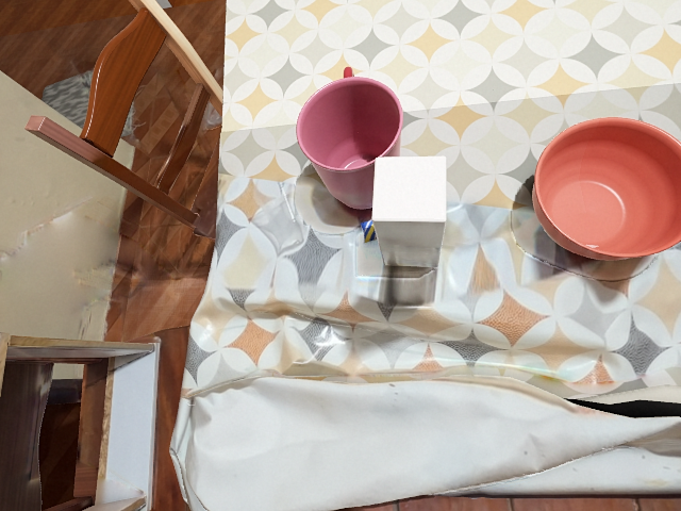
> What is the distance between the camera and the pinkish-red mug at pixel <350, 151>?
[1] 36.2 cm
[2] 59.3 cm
2
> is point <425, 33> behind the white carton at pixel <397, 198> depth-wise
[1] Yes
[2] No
1
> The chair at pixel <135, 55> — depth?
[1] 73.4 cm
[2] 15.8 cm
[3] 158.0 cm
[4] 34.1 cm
1
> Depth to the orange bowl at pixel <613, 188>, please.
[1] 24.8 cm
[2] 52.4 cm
2
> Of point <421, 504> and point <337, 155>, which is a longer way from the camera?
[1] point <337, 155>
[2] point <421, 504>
1
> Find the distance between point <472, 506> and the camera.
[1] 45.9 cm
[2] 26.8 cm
1
